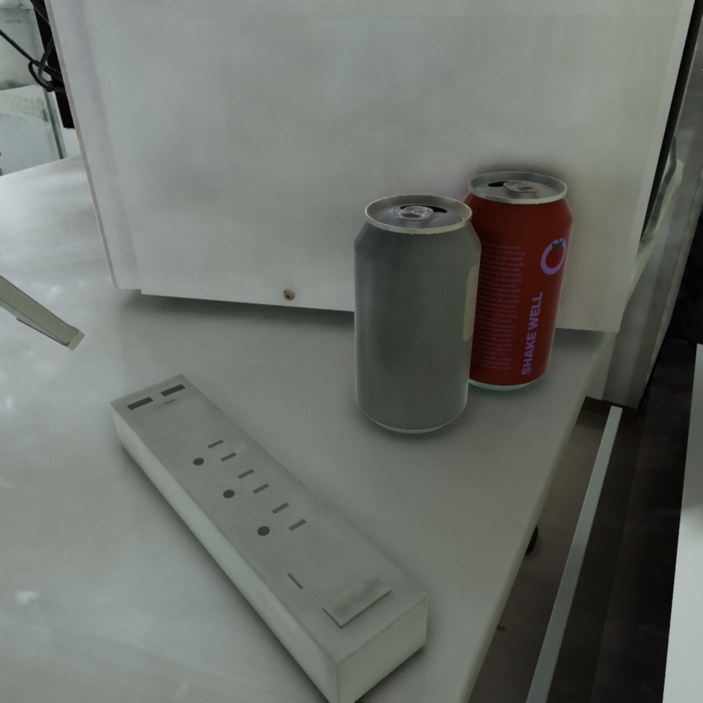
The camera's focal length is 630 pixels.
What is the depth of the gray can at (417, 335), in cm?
34.3
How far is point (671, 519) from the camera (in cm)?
130.1
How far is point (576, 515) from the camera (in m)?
1.313
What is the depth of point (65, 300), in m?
0.517
